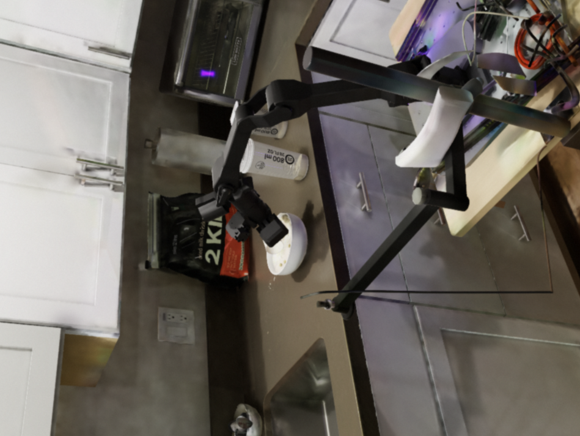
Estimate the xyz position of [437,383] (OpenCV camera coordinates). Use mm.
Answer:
(336, 374, 1549)

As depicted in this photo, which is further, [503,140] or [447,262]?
[447,262]

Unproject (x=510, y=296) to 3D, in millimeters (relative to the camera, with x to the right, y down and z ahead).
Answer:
(589, 210, 1828)

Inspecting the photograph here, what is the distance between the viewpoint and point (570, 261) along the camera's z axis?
84.97 inches

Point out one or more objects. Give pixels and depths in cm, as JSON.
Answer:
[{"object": "open blender bottle", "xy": [275, 166], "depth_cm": 181.4}, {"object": "white curved shell", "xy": [446, 116], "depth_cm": 99.9}, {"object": "paper towel roll", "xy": [174, 149], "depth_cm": 227.4}]

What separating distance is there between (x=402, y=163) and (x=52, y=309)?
37.75 inches

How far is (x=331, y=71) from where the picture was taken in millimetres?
1004

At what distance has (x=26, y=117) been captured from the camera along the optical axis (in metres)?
1.925

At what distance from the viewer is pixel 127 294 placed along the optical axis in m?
2.092

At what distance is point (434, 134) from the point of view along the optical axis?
100.9cm

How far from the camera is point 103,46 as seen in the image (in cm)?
215.7

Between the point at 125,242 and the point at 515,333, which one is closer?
the point at 515,333

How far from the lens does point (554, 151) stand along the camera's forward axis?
7.597ft

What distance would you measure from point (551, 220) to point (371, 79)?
144.7 cm

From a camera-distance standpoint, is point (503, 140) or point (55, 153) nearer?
point (503, 140)

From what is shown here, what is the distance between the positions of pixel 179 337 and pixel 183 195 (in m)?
0.454

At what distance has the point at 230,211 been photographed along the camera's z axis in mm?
2186

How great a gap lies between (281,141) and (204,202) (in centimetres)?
54.4
